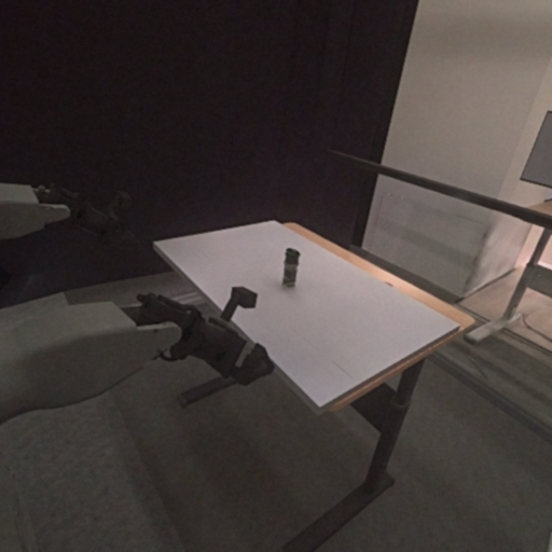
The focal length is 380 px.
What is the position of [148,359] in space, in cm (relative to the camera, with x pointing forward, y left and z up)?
(47.9, 16.3, -10.7)

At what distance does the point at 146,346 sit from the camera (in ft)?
1.55

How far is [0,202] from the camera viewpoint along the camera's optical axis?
76.6 centimetres

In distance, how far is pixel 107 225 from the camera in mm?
954

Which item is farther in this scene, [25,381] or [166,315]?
[166,315]

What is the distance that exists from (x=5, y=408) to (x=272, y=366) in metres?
0.37

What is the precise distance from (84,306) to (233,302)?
0.706 ft

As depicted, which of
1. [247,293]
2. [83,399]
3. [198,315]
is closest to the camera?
[83,399]

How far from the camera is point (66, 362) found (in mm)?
413

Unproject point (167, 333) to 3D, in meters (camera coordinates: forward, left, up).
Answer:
(0.488, 0.141, -0.075)

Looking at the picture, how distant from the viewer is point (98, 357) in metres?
0.43

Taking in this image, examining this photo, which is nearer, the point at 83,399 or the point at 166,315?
the point at 83,399

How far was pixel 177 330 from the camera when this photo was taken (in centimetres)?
49.6

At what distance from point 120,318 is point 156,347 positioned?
0.06m

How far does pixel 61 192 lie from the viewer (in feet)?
2.81

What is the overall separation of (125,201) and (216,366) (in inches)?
22.28

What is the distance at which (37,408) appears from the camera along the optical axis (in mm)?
415
